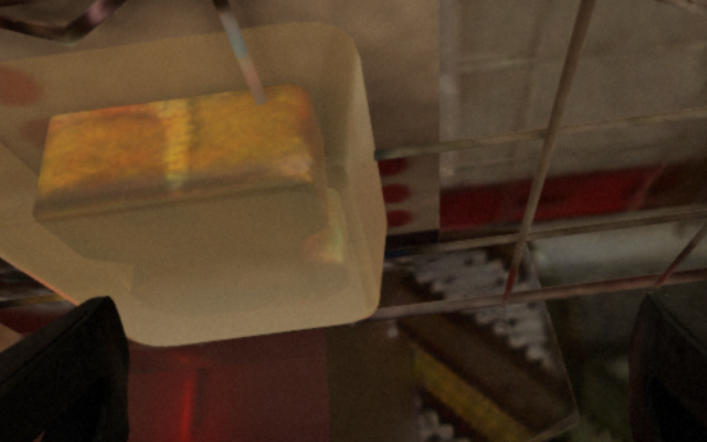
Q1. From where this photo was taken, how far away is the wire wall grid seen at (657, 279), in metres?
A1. Close to 0.192 metres.

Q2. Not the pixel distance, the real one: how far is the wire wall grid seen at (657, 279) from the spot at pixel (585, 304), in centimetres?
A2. Estimated: 11.1 centimetres.

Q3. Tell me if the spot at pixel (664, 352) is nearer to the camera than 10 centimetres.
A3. Yep.

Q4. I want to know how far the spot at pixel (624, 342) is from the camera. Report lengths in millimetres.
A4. Close to 290 millimetres.

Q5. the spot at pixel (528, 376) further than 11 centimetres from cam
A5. Yep.

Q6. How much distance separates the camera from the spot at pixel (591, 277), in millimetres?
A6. Roughly 305 millimetres.

